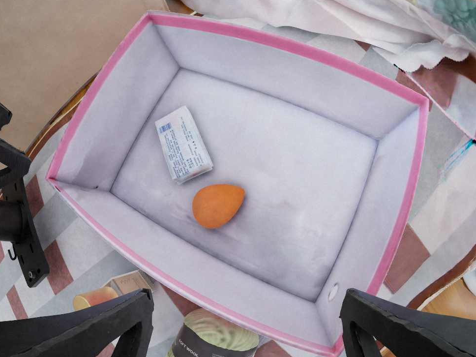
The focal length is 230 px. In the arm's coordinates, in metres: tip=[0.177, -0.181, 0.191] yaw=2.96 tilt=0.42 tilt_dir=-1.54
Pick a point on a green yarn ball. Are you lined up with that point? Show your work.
Green yarn ball: pixel (213, 349)
Spot straight below the gripper: (262, 252)
Gap right in the image ≈ -0.038 m
Gap up in the image ≈ -0.082 m
Image right, in the arm's axes = (cos(yaw), sin(yaw)) = (cos(2.96), sin(2.96)) = (-0.984, 0.181)
Image up, in the arm's axes = (-sin(yaw), cos(yaw)) = (-0.181, -0.984)
Move = gap right × image right + gap up × image up = -0.038 × (-0.984, 0.181) + (-0.082) × (-0.181, -0.984) = (0.052, 0.074) m
New position = tip + move = (0.177, -0.181) + (0.052, 0.074) = (0.229, -0.107) m
Length of the move = √(0.052² + 0.074²) = 0.090 m
Lined up (within 0.02 m)? 0.090 ≥ 0.02, so no
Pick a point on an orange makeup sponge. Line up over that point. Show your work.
Orange makeup sponge: pixel (209, 202)
Spot straight below the gripper: (262, 252)
Gap right in the image ≈ -0.048 m
Gap up in the image ≈ 0.052 m
Image right, in the arm's axes = (cos(yaw), sin(yaw)) = (cos(2.96), sin(2.96)) = (-0.984, 0.181)
Image up, in the arm's axes = (-sin(yaw), cos(yaw)) = (-0.181, -0.984)
Move = gap right × image right + gap up × image up = -0.048 × (-0.984, 0.181) + 0.052 × (-0.181, -0.984) = (0.038, -0.060) m
New position = tip + move = (0.177, -0.181) + (0.038, -0.060) = (0.215, -0.241) m
Length of the move = √(0.038² + (-0.060)²) = 0.071 m
Lined up before moving (within 0.02 m)? 0.071 ≥ 0.02, so no
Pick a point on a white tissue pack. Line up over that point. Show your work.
White tissue pack: pixel (179, 125)
Spot straight below the gripper: (262, 252)
Gap right in the image ≈ -0.090 m
Gap up in the image ≈ 0.138 m
Image right, in the arm's axes = (cos(yaw), sin(yaw)) = (cos(2.96), sin(2.96)) = (-0.984, 0.181)
Image up, in the arm's axes = (-sin(yaw), cos(yaw)) = (-0.181, -0.984)
Move = gap right × image right + gap up × image up = -0.090 × (-0.984, 0.181) + 0.138 × (-0.181, -0.984) = (0.064, -0.152) m
New position = tip + move = (0.177, -0.181) + (0.064, -0.152) = (0.241, -0.333) m
Length of the move = √(0.064² + (-0.152)²) = 0.165 m
Lined up before moving (within 0.02 m)? 0.165 ≥ 0.02, so no
